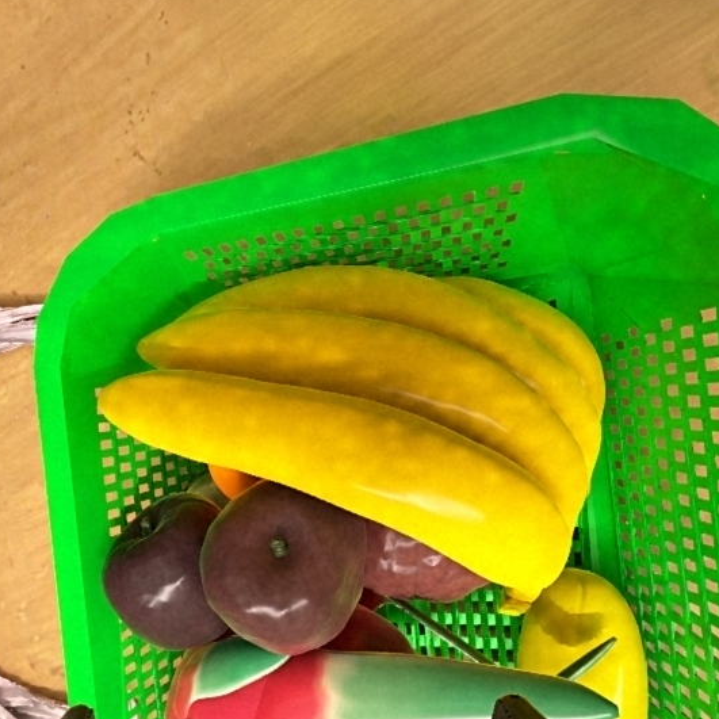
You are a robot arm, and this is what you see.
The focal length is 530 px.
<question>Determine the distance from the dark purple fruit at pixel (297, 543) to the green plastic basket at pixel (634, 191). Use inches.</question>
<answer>~6.2in</answer>
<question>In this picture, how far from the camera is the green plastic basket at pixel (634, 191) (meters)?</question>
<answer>Close to 0.199m.</answer>
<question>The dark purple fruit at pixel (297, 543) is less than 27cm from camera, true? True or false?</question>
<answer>True</answer>
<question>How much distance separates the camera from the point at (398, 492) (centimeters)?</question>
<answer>It's about 15.1cm away.</answer>
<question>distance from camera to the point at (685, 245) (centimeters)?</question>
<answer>The point at (685, 245) sits about 20.0cm away.</answer>
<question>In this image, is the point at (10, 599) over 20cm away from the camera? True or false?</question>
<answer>True</answer>
